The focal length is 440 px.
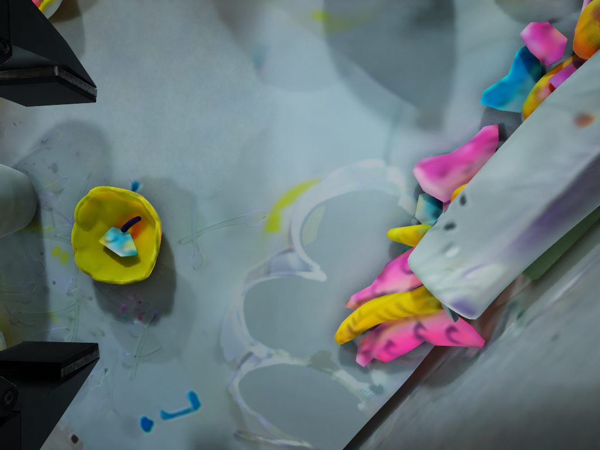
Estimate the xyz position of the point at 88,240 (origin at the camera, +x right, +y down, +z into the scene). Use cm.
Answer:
(-13.0, 1.0, 27.0)

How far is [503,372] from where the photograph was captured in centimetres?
17.6

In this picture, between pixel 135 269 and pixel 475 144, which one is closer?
pixel 475 144

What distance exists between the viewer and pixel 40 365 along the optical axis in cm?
13.4

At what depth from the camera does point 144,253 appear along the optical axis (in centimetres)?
26.7

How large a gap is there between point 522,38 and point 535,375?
0.156 meters

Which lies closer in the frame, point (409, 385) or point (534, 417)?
point (534, 417)

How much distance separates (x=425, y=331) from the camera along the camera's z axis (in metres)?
0.224

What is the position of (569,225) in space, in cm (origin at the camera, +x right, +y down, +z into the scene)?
(11.0, 0.0, 17.8)

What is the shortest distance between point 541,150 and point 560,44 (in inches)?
2.36

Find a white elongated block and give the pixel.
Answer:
(563, 132)

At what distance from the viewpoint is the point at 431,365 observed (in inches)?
9.96

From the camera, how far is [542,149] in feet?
0.602

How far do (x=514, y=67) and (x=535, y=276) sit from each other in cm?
10.3

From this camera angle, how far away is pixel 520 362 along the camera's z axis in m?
0.170

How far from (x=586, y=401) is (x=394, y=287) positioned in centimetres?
10.8

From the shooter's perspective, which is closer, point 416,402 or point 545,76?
point 545,76

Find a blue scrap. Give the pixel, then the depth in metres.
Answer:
(119, 245), 0.265 metres

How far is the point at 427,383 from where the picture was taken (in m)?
0.238
